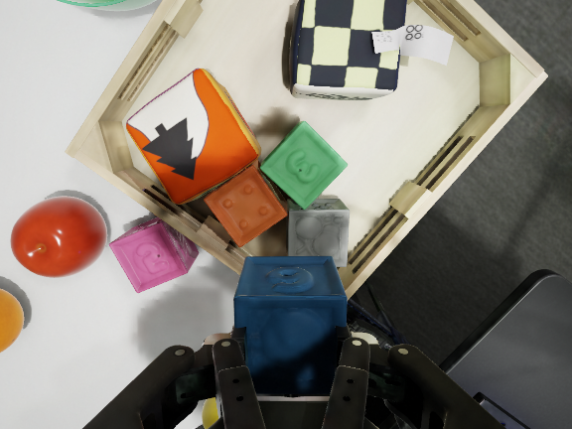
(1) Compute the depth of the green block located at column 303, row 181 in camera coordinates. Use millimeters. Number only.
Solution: 319
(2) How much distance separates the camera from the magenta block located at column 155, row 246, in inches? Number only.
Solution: 13.1
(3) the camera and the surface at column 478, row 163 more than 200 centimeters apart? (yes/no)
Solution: no
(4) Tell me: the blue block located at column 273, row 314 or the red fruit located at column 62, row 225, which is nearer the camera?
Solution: blue block
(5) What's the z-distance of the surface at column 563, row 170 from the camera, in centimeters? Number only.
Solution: 112.7
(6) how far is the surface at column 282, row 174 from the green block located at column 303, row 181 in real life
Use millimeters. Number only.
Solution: 19
